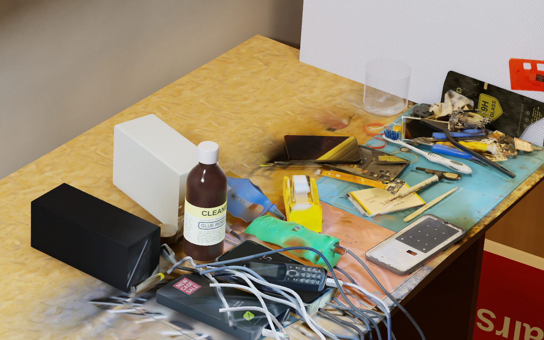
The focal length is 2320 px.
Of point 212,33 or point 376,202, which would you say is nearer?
point 376,202

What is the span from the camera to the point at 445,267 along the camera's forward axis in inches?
125.60

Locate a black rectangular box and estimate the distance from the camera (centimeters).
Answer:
[71, 233], 307.6 centimeters

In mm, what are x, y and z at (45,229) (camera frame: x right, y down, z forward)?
(-304, 80, 3106)

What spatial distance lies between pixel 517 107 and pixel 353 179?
0.292 m

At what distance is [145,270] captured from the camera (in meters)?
3.072

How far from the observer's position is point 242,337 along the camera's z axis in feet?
9.769

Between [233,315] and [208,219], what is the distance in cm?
15.9

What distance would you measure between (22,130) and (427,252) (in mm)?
605

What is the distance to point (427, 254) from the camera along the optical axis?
3169 mm

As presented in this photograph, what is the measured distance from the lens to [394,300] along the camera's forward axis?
10.055 ft

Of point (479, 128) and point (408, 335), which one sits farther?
point (408, 335)

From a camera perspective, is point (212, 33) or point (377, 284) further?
point (212, 33)

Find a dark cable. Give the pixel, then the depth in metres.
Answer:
[218, 263], 3.028 metres

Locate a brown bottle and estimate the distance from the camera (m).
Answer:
(209, 240), 3.112 m

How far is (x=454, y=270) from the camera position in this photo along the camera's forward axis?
3.630 meters

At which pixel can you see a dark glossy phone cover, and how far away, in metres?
(331,148), 3.401 metres

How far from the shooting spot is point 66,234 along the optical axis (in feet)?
10.116

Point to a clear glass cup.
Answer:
[389,98]

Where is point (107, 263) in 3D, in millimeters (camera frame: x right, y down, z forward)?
(-218, 124, 3056)

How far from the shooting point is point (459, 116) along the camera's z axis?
11.353 feet

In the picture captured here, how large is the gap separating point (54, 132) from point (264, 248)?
1.351ft
